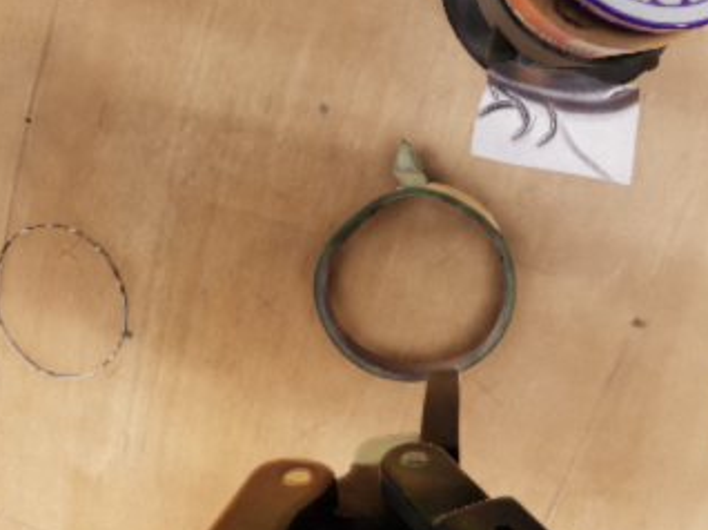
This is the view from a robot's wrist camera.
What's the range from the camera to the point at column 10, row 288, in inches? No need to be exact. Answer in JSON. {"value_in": 14}
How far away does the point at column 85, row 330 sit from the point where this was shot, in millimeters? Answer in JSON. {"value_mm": 348}
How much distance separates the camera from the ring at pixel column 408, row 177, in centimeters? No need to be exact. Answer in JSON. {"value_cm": 30}
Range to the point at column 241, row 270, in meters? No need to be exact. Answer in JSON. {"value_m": 0.33}
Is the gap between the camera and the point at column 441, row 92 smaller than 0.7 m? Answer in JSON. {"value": true}
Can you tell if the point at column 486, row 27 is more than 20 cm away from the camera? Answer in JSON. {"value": true}
